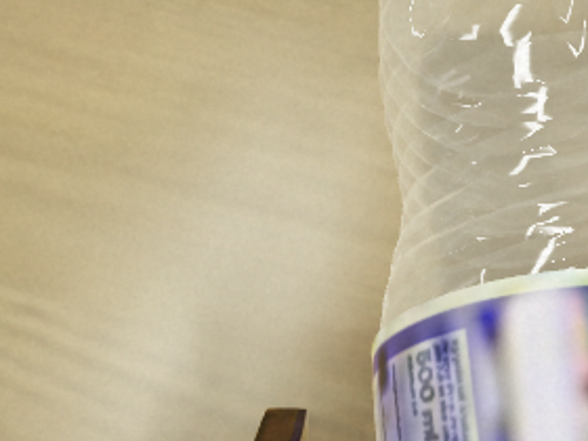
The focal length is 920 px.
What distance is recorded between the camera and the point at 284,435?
0.141 meters

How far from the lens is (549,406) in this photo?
0.405ft

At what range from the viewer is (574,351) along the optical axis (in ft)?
0.414

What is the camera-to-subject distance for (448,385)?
0.133 metres
